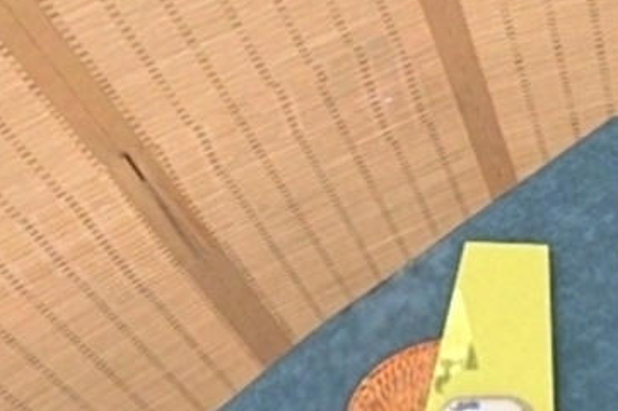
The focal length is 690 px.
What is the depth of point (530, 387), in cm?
50.8
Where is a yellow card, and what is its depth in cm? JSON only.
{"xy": [485, 393], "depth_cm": 51.5}
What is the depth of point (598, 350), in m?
0.527
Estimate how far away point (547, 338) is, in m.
0.535
